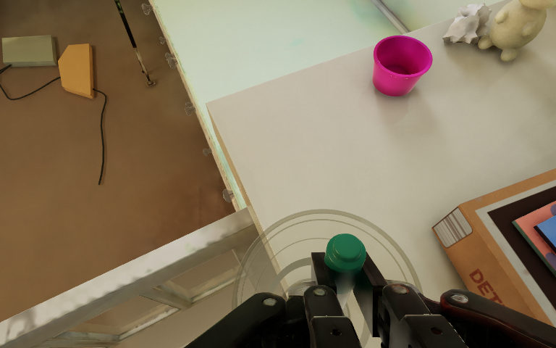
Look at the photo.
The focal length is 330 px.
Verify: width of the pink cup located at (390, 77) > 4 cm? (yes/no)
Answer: Yes.
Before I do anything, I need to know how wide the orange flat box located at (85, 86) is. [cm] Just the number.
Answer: 17.1
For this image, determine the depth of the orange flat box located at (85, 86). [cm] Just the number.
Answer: 176.5
